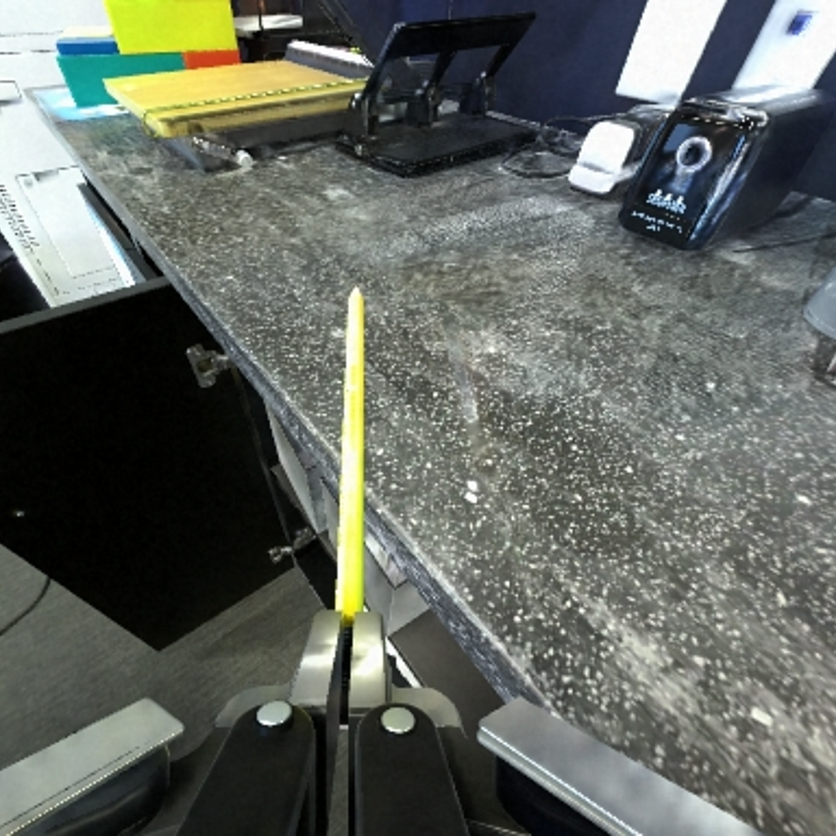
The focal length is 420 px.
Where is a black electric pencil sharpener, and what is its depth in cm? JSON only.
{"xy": [734, 149], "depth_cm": 30.5}
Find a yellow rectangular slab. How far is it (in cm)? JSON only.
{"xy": [207, 125], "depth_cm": 48.0}
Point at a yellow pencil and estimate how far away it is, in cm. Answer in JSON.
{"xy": [355, 508], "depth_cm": 12.8}
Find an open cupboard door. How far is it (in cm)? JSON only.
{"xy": [136, 414], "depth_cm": 46.8}
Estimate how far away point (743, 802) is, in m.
0.127
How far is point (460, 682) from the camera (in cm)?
47.3
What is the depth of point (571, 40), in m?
0.573
